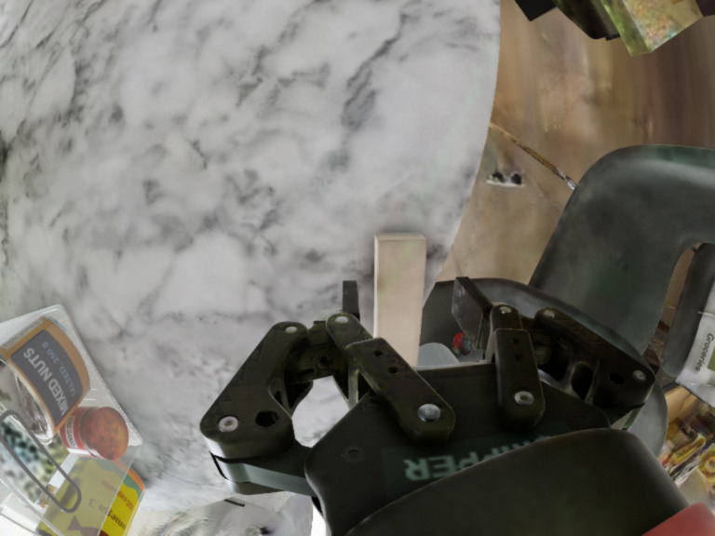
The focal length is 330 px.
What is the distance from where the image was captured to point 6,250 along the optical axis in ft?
0.52

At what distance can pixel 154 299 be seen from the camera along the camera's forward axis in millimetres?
179

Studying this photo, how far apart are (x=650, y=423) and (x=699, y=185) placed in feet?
1.17

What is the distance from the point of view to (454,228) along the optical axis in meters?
0.17

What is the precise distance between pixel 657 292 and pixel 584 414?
2.560 ft

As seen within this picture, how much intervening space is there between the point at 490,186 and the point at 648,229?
490mm

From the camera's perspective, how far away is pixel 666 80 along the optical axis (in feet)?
2.52

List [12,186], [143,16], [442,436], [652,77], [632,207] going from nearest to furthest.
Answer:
[442,436] < [143,16] < [12,186] < [632,207] < [652,77]

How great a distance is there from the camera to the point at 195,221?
0.17 metres

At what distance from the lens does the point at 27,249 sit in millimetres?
161

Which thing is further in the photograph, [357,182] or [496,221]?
[496,221]

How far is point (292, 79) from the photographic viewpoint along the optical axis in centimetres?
14.5

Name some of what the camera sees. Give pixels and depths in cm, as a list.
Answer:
- wooden block [400, 322]: 17.4 cm

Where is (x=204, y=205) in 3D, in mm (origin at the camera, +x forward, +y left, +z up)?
(163, 82, 34)

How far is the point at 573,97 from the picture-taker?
813mm

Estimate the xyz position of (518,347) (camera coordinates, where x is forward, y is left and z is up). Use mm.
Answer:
(92, -49, -24)

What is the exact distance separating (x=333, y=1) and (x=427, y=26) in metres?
0.05

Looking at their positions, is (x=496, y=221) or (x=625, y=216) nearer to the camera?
(x=625, y=216)
